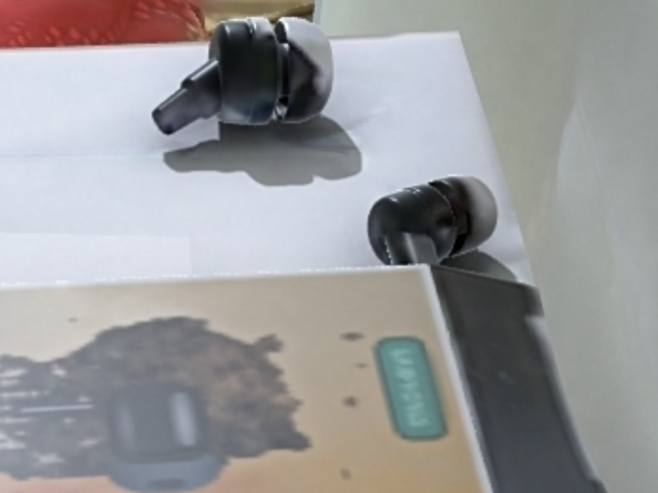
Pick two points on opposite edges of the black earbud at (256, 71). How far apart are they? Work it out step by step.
True span ≈ 2.5 cm
Edge pixels: (184, 79), (333, 64)
Apparent span = √((333 − 184)² + (79 − 64)²) = 150 px
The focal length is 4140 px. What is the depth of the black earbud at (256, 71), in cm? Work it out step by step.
Distance = focal length × true span / apparent span = 4140 × 2.5 / 150 = 69.0 cm
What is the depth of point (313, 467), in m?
0.58
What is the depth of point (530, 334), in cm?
61.1
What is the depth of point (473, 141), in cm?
70.1
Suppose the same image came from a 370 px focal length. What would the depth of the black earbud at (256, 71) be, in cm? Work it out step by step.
Distance = focal length × true span / apparent span = 370 × 2.5 / 150 = 6.2 cm
